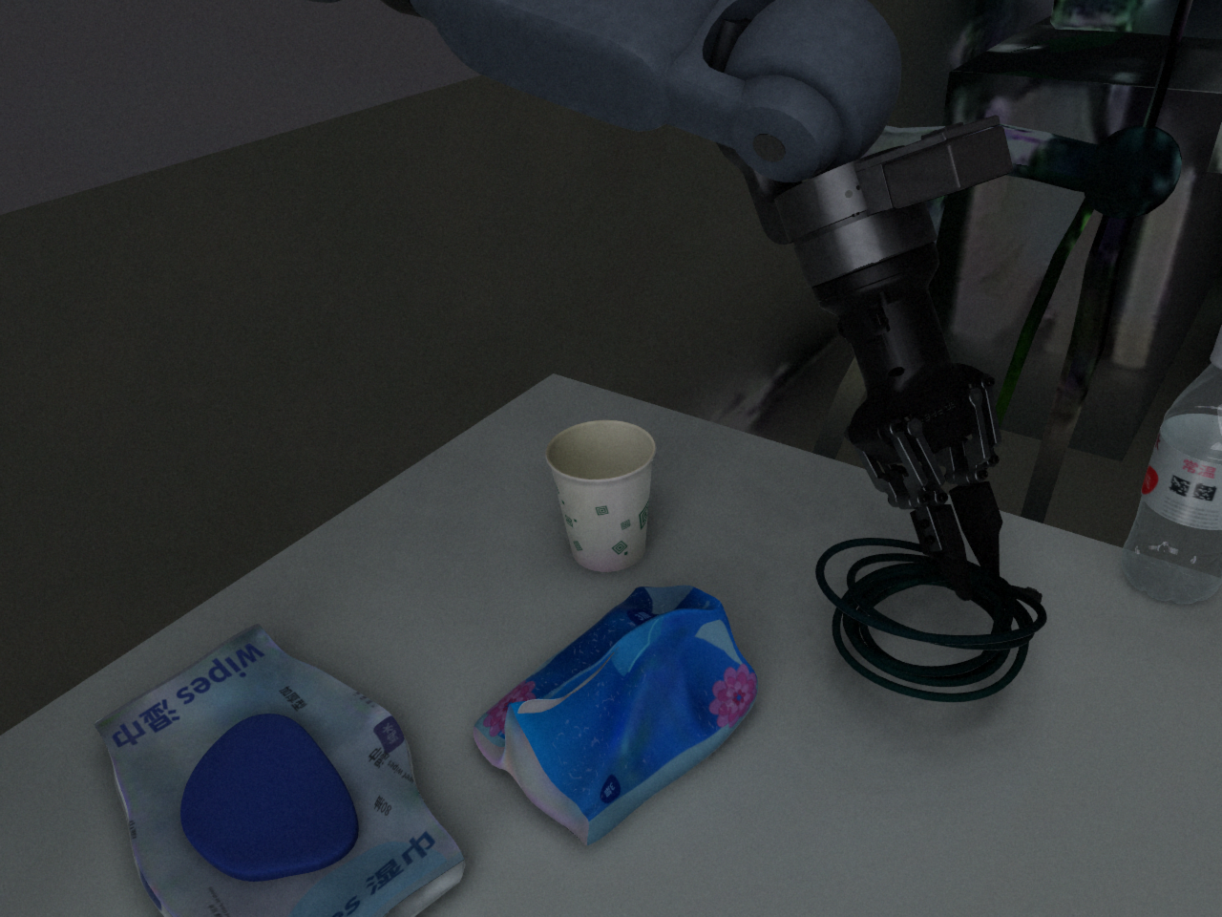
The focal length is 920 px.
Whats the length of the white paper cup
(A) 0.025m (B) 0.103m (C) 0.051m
(B) 0.103m
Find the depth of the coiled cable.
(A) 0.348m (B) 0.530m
(B) 0.530m
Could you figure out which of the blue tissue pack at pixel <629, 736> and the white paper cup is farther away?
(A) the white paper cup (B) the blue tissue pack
(A) the white paper cup
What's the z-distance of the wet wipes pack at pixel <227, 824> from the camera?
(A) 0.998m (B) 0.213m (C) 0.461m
(C) 0.461m
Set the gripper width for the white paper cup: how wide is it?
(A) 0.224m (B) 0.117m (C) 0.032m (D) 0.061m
(D) 0.061m
